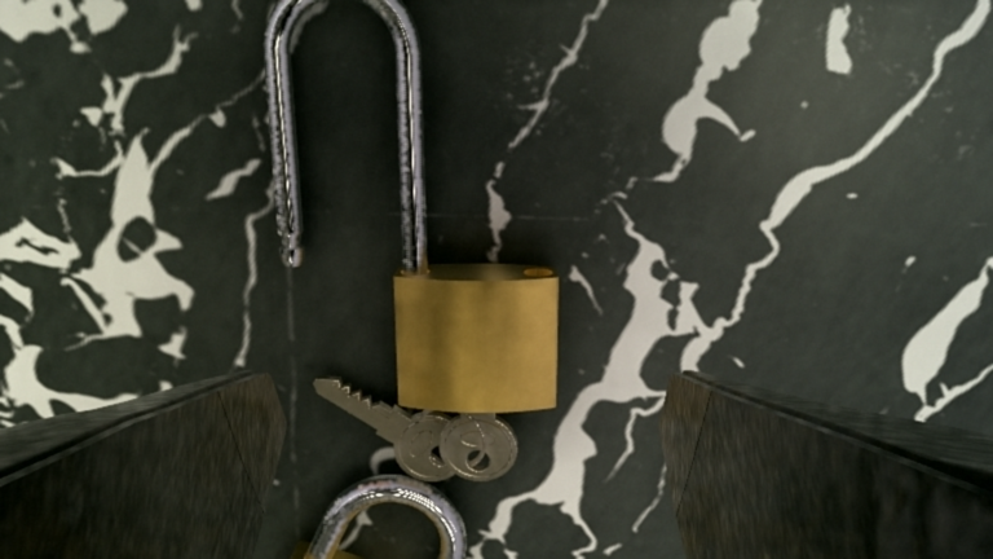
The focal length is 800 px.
Ignoring sideways offset, the spot at pixel (x=803, y=54) is ahead of the fingertips along the gripper's axis by 2.4 inches.
Ignoring sideways offset, the brass padlock at (x=493, y=366) is ahead of the fingertips along the gripper's axis by 1.1 inches.
Ignoring sideways offset, the spot at pixel (x=83, y=383) is ahead of the fingertips along the gripper's axis by 1.5 inches.
Ignoring sideways offset, the spot at pixel (x=583, y=462) is ahead of the fingertips along the gripper's axis by 1.2 inches.
